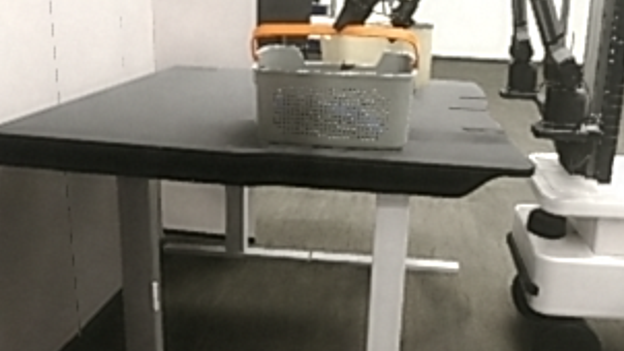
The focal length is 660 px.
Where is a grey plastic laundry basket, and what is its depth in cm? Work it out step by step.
Pixel: (399, 87)
Opposite edges: (254, 84), (413, 90)
Size in pixels = √((413 - 254)² + (90 - 84)²) = 159 px
Real size ≈ 34.8 cm
Distance = focal length · real size / size in pixels = 660 · 34.8 / 159 = 144.5 cm
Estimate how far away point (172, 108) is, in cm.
180.0
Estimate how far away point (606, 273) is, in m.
1.79
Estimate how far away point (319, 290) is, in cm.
243.4
